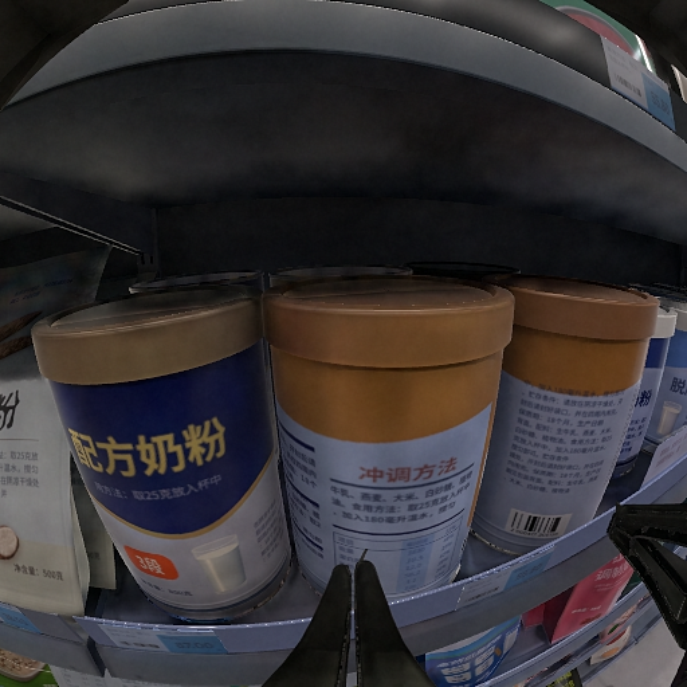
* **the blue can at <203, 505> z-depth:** 14.6 cm
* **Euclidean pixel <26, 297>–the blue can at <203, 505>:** 25.6 cm
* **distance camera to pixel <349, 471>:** 14.7 cm
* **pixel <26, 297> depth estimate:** 22.1 cm
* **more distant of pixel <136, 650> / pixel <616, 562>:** pixel <616, 562>
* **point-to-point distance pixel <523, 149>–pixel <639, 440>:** 30.6 cm
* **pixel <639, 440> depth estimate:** 26.1 cm
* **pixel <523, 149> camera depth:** 16.3 cm
